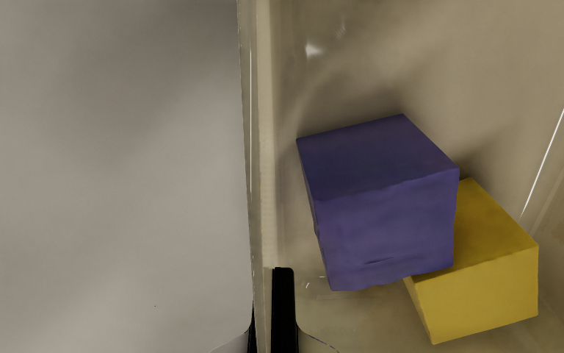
Query: What's the camera depth reading for the purple cube seen at (x=398, y=216)? Roughly is fine.
Result: approx. 15 centimetres
Query: Range to the yellow block seen at (x=490, y=244)? Roughly is fine.
Result: approx. 17 centimetres
Query: 7 centimetres: is the spot at pixel (x=459, y=26) farther than that from the camera?
Result: yes
Query: How far is the yellow block seen at (x=490, y=244) away from the purple cube seen at (x=398, y=216)? Roughly is fine.
Result: approx. 6 centimetres
Query: Checking: how far is the spot at pixel (x=549, y=347) from the spot at pixel (x=142, y=285)? Roughly is fine.
Result: approx. 29 centimetres
Query: how much behind the spot at pixel (x=419, y=182) is the spot at pixel (x=208, y=210)
Roughly is fine.
Result: approx. 11 centimetres
Query: Please report the distance between the lens and the spot at pixel (x=403, y=26). Roughly is fine.
Result: approx. 16 centimetres
Query: In terms of depth, which comes first from the camera: the spot at pixel (x=549, y=347) or the spot at pixel (x=142, y=285)?
Result: the spot at pixel (x=549, y=347)
